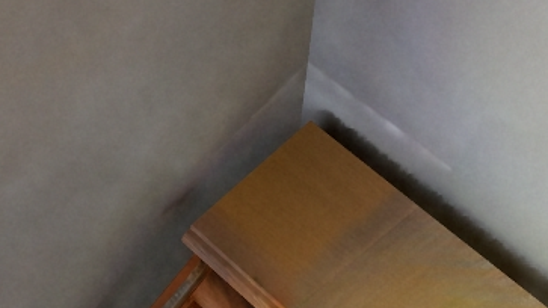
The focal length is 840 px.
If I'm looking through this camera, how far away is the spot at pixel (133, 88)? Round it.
71 centimeters.
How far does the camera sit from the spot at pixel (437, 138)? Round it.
86 centimeters.
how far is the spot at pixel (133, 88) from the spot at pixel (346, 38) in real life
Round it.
26 centimeters.
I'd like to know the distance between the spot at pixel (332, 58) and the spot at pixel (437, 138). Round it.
14 centimeters.
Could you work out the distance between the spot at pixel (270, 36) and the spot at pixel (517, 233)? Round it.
32 centimeters.
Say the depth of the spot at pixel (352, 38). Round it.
86 centimeters.
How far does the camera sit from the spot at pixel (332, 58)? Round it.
91 centimeters.
